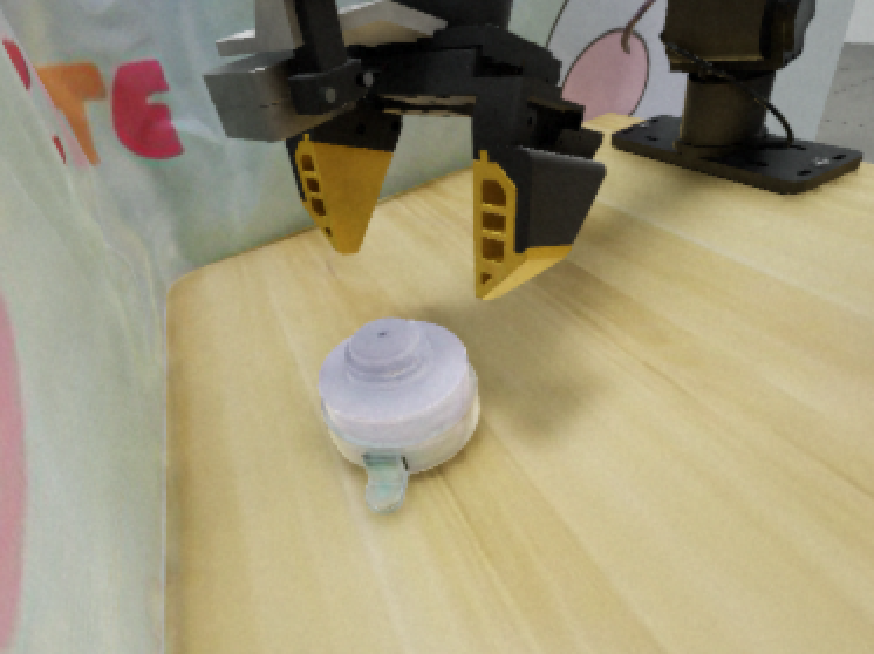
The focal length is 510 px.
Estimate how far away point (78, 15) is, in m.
0.390
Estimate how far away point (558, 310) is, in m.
0.349
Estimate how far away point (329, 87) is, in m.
0.165
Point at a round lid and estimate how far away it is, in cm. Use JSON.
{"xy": [399, 402], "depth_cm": 25.0}
